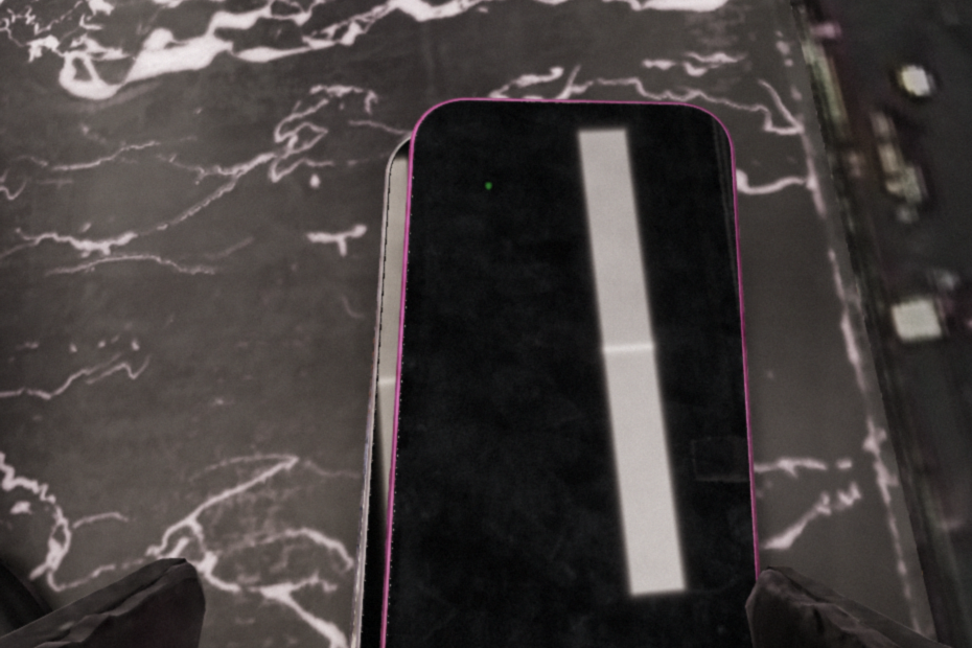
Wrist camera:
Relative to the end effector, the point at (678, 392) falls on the right.
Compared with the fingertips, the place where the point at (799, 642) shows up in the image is lower.
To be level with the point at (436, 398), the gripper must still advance 4.2 cm.
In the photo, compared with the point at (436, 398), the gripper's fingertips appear lower.
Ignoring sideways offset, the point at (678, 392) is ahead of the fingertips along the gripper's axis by 4.2 cm.
